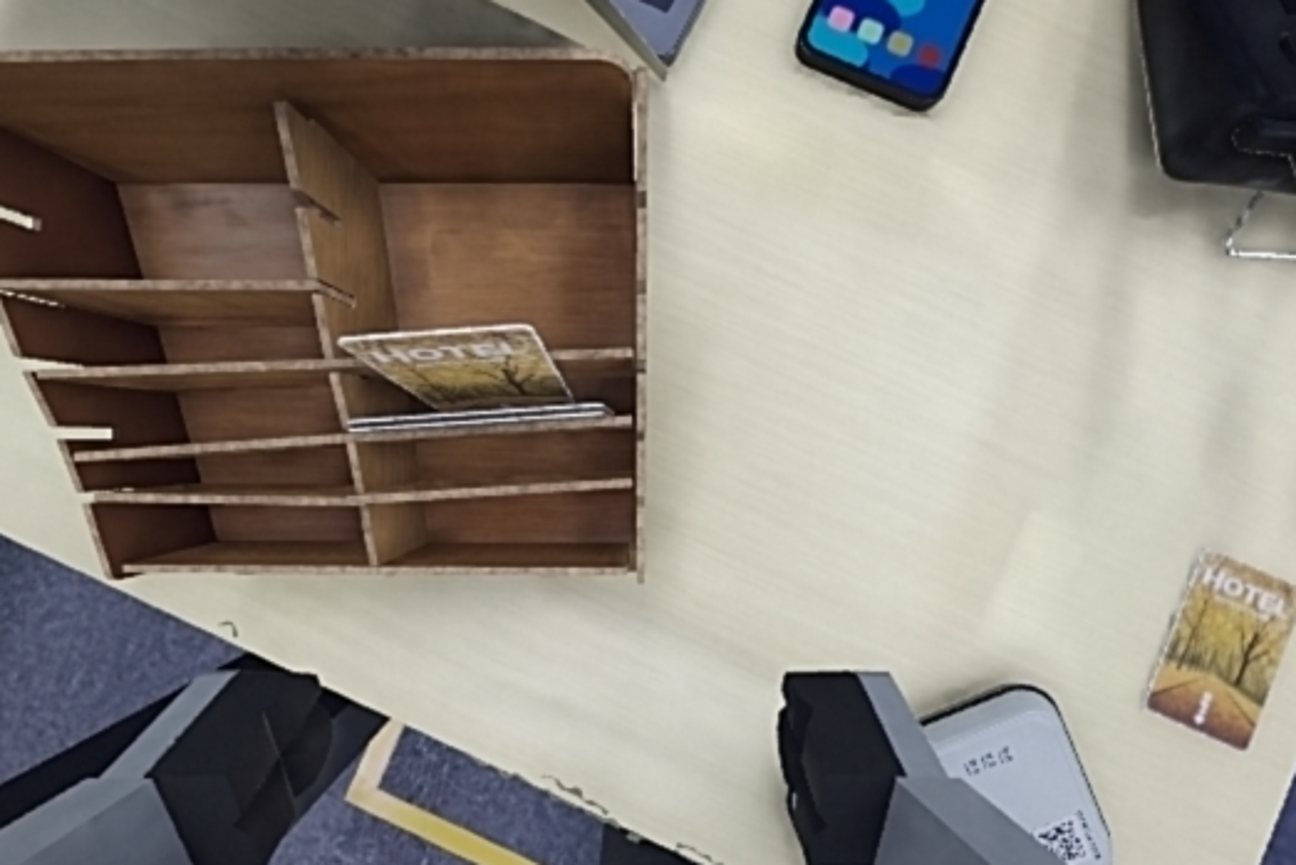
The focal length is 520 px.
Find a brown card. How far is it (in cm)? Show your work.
Location: (1222, 605)
Endpoints: (1193, 730), (1257, 567)
Size in pixels = √((1257 - 1193)² + (730 - 567)²) = 175 px
True size ≈ 8.6 cm
Distance = focal length · true size / size in pixels = 520 · 8.6 / 175 = 25.6 cm
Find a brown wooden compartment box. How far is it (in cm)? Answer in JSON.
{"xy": [231, 402], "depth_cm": 22.3}
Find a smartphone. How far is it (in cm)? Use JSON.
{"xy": [883, 30], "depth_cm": 26.4}
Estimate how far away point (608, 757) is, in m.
0.26
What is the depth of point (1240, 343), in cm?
26.5
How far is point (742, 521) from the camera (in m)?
0.26
